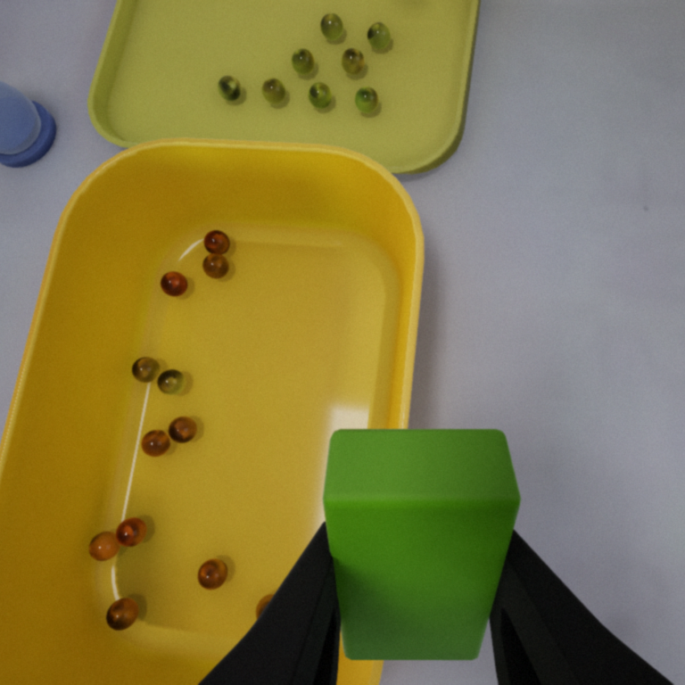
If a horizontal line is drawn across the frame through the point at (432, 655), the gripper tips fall above it.
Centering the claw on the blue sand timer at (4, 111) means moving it 20.9 cm left and 7.5 cm up.
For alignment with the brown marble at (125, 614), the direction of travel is left.
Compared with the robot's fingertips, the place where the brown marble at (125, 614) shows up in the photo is lower.
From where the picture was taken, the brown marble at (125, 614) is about 22.0 cm away.
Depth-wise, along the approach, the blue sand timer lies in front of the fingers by 21.8 cm.
